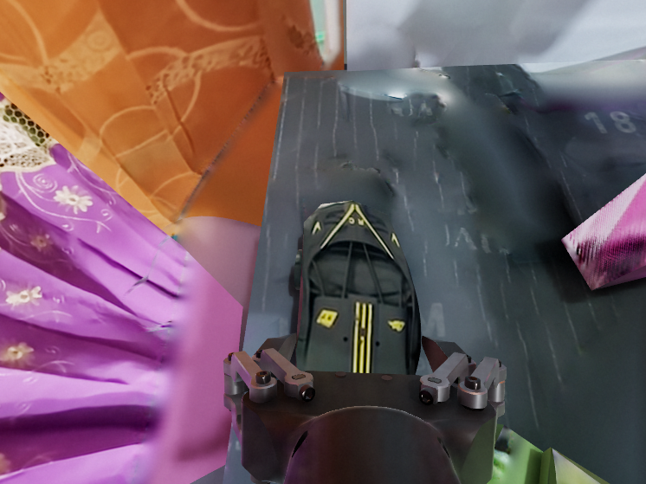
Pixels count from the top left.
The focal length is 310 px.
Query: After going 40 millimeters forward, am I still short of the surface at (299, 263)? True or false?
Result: False.
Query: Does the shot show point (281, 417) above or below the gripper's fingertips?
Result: Below.
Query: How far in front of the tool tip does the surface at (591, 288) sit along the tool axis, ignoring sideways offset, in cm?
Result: 4.6 centimeters.
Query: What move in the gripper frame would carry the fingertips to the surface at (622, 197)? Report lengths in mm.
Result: Right 189 millimeters, up 101 millimeters, forward 6 millimeters.
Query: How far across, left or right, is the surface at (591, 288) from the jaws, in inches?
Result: Right 7.9 inches.
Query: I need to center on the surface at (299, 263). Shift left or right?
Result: Left.
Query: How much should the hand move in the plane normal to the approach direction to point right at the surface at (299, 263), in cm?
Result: Left 4.7 centimeters, up 5.2 centimeters.
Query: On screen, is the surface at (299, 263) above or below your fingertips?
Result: Above.
